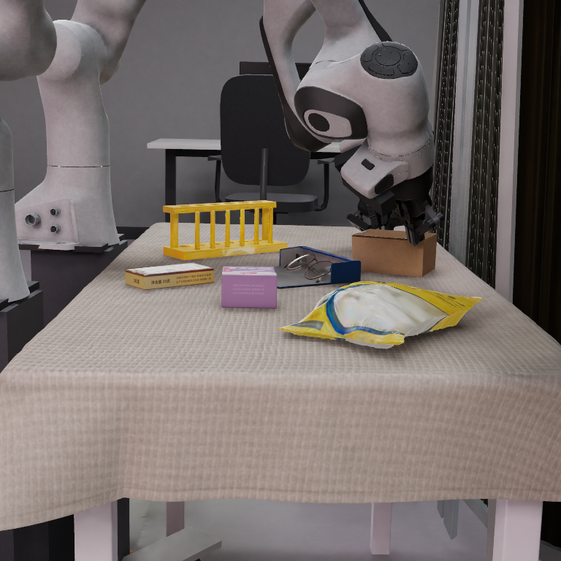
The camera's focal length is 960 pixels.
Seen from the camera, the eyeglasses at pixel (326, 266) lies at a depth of 1.44 m.
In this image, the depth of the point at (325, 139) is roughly 1.73 m.
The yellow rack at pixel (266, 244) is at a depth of 1.70 m.
